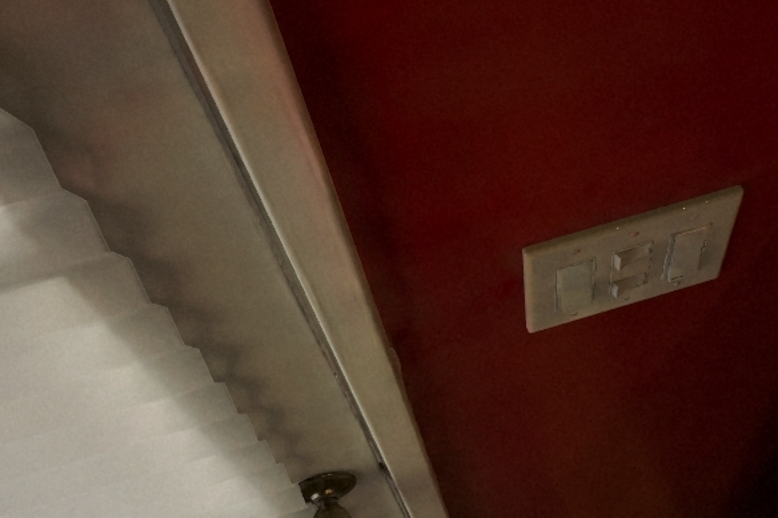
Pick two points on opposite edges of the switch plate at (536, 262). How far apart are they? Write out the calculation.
True span: about 17.0 cm
Opposite edges: (525, 290), (732, 230)
Apparent span = sqrt((732 - 525)^2 + (290 - 230)^2) = 216 px
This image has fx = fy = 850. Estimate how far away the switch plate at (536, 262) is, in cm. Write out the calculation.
Distance = focal length * true span / apparent span = 850 * 17.0 / 216 = 66.9 cm
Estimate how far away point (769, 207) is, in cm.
66.5
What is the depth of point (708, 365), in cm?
89.0
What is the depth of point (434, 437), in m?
0.854
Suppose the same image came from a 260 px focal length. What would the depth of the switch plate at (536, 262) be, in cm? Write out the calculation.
Distance = focal length * true span / apparent span = 260 * 17.0 / 216 = 20.5 cm
